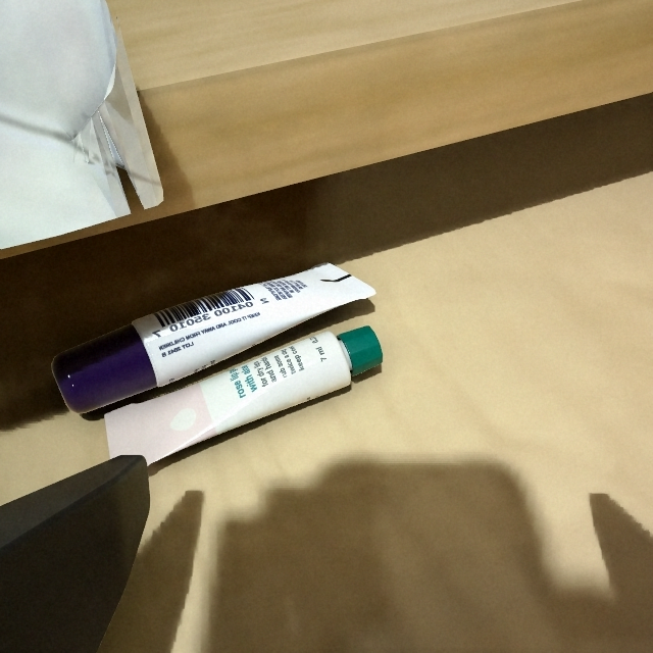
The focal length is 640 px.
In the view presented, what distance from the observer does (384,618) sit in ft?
0.424

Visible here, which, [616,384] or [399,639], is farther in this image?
[616,384]

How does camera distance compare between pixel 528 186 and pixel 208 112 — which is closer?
pixel 208 112

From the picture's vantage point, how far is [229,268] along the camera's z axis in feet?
0.644

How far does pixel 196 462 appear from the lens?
0.153 m

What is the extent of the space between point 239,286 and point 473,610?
0.356 feet

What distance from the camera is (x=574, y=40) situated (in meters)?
0.152

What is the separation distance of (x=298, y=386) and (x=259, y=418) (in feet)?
0.050

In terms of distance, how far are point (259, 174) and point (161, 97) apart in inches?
1.13

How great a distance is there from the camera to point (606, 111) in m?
0.254

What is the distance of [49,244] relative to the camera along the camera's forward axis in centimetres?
13.5

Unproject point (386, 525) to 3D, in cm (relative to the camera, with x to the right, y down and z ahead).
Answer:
(1.3, 4.4, 14.2)

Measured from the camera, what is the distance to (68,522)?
8.1cm

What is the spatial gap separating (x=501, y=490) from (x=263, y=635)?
0.061 metres

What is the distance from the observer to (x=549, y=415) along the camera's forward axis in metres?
0.161

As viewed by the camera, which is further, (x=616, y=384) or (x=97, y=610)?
(x=616, y=384)

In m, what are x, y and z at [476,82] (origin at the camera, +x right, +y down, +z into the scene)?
(0.035, -0.057, 0.149)
